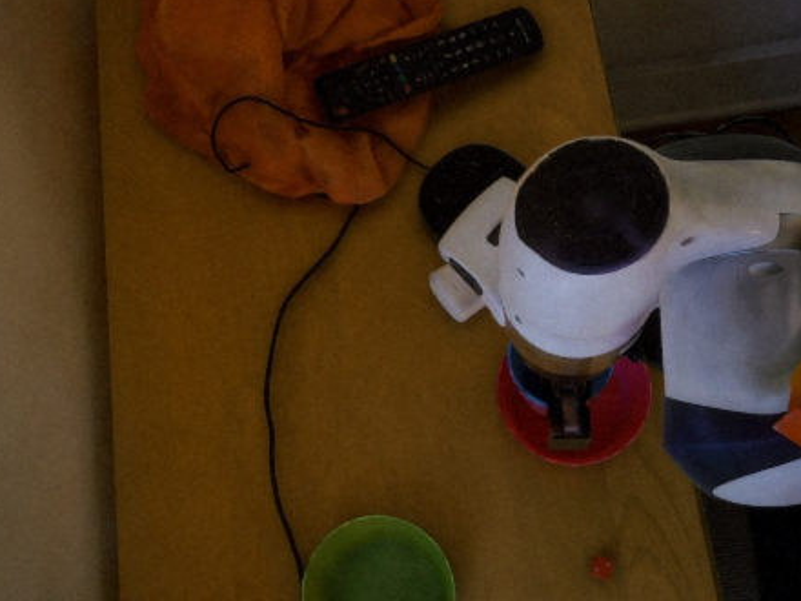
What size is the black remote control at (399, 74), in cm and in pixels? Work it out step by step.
Physical size ~ 21.8 cm
Endpoints: (318, 103), (538, 26)
Size in pixels = sqrt((538 - 318)**2 + (103 - 26)**2) = 233 px
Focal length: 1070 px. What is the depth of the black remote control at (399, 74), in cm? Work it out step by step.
Distance from the camera = focal length * physical size / size in pixels = 1070 * 21.8 / 233 = 100.1 cm
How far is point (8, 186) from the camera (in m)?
0.873
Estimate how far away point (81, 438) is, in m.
0.938
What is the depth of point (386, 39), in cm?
97.0
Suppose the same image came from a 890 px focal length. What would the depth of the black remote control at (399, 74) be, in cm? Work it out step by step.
Distance from the camera = focal length * physical size / size in pixels = 890 * 21.8 / 233 = 83.3 cm
